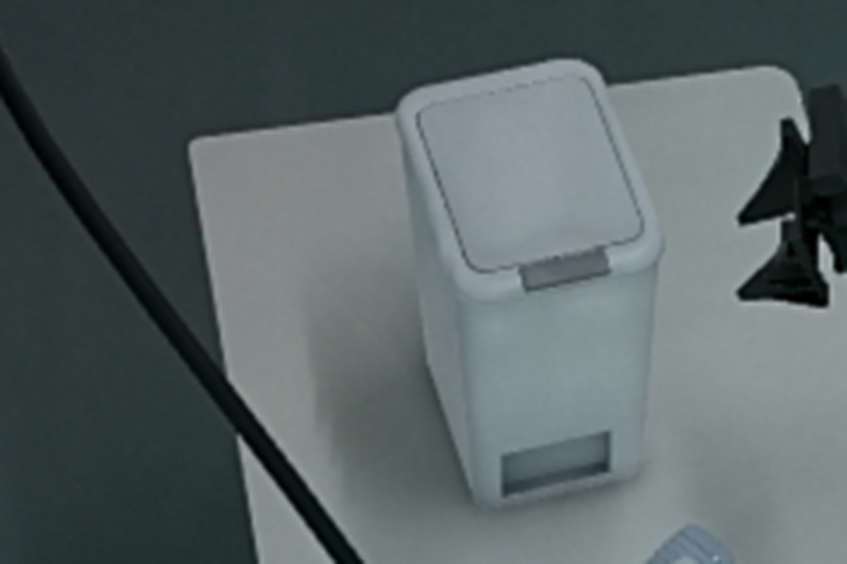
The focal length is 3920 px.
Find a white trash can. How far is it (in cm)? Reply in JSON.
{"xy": [582, 218], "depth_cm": 334.3}
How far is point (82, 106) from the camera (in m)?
4.79
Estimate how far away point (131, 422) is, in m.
4.54
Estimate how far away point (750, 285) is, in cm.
323.1
